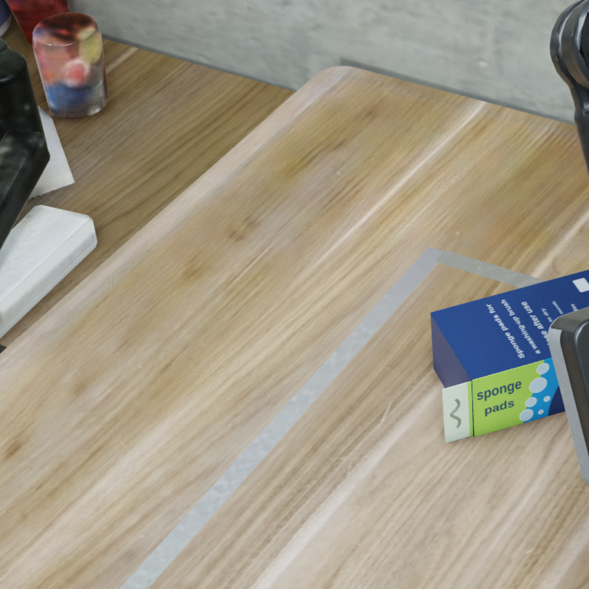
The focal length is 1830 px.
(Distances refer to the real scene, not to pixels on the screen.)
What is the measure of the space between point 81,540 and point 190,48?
767mm

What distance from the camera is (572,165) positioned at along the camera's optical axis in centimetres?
166.7

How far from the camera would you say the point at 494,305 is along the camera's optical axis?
142.8cm

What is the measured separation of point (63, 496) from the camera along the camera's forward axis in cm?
139.3

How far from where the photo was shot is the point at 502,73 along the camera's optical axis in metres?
1.74

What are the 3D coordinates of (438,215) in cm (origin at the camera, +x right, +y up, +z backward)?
(12.8, 7.0, -162.6)

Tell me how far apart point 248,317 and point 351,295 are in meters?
0.09

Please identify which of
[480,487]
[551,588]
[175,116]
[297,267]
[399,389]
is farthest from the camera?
[175,116]

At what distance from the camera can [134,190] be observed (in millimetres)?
1797

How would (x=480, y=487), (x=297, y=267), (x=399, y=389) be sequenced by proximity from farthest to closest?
1. (x=297, y=267)
2. (x=399, y=389)
3. (x=480, y=487)

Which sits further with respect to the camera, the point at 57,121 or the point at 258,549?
the point at 57,121

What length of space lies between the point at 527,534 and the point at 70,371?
1.357ft

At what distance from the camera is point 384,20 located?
179.2cm

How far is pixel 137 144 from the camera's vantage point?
1.86 meters

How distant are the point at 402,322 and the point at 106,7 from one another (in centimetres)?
67.5

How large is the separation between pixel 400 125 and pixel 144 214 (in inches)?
10.26

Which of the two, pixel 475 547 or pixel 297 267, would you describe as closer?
pixel 475 547

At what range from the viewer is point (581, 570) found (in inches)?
50.62

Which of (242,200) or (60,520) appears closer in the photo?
(60,520)

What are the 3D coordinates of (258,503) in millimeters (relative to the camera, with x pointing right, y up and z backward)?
(-27, -156, -1367)

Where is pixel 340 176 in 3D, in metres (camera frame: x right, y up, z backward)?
(0.042, 0.109, -1.688)

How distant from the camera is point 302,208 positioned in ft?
5.43

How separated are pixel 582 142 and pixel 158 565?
456 millimetres
